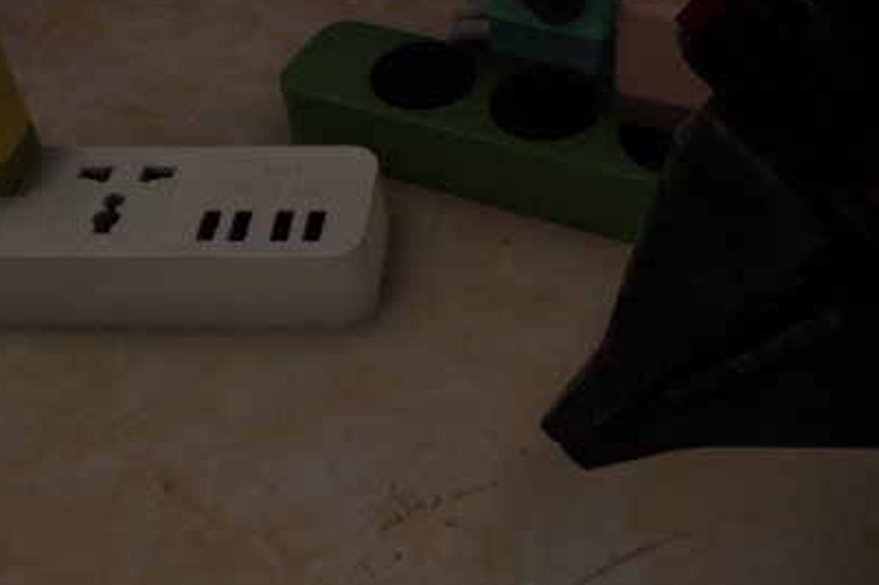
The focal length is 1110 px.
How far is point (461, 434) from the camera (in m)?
0.30
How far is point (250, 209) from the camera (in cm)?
33.1
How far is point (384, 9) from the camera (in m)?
0.47
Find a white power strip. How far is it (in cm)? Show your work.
Pixel: (286, 218)
Edges: (111, 147), (111, 323)
Size in pixels = 323 − 147 = 176 px
Physical size ≈ 5.7 cm
Depth = focal length × physical size ÷ size in pixels = 1110 × 5.7 ÷ 176 = 35.9 cm
